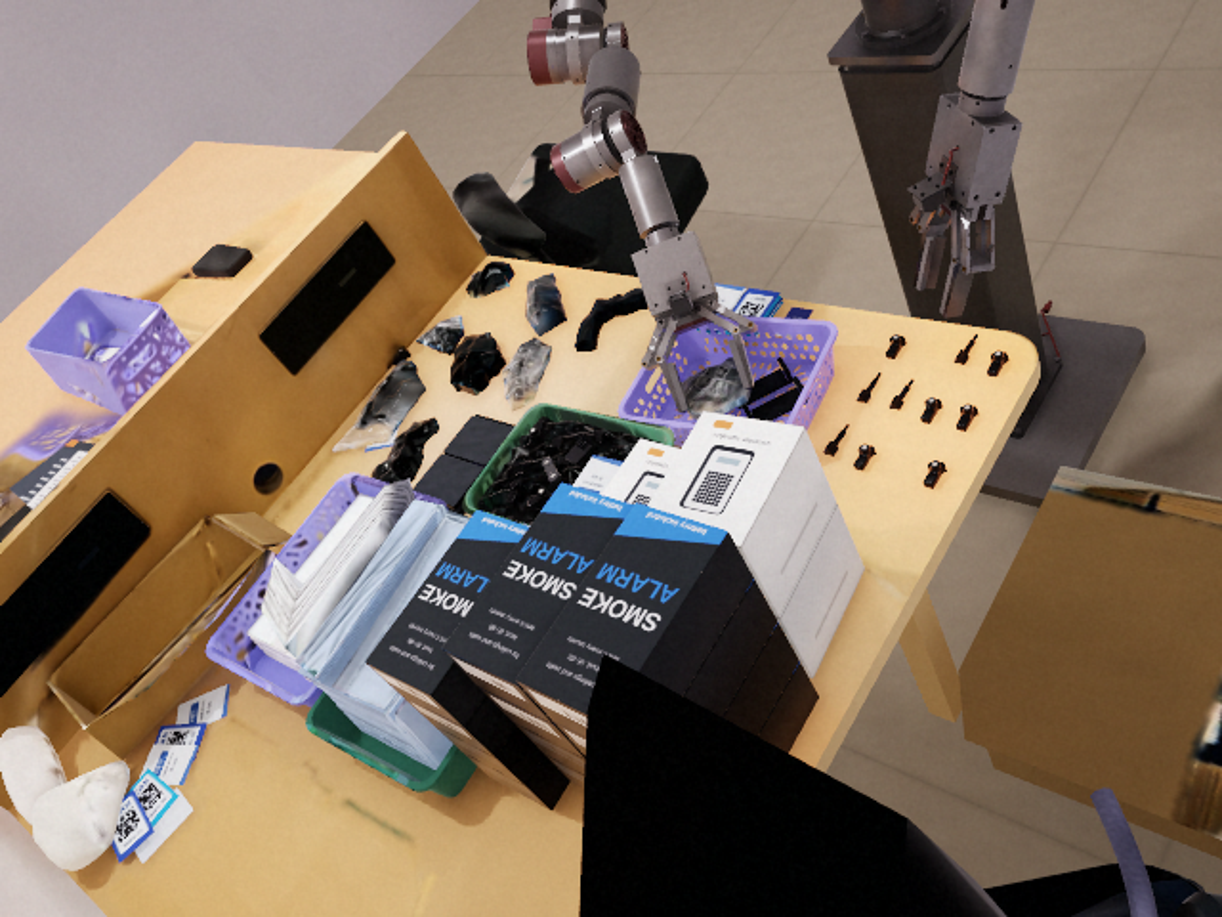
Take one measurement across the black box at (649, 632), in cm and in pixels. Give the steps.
True span ≈ 11.7 cm
Opposite edges: (580, 584), (700, 667)
Apparent span = sqrt((700 - 580)^2 + (667 - 584)^2) = 146 px
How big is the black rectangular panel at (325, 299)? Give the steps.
True span ≈ 23.6 cm
Opposite edges: (277, 353), (379, 241)
Apparent span = sqrt((379 - 277)^2 + (353 - 241)^2) = 151 px
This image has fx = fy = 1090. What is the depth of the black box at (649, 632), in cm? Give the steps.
Depth = focal length * true span / apparent span = 1090 * 11.7 / 146 = 87.3 cm
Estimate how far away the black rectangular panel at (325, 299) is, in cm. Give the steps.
Depth = focal length * true span / apparent span = 1090 * 23.6 / 151 = 170.4 cm
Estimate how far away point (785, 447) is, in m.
0.970
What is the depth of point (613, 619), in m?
0.861
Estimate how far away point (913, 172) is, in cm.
164.8
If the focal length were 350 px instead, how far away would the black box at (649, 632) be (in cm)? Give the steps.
Depth = focal length * true span / apparent span = 350 * 11.7 / 146 = 28.0 cm
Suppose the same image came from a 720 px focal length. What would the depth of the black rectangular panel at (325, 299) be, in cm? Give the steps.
Depth = focal length * true span / apparent span = 720 * 23.6 / 151 = 112.5 cm
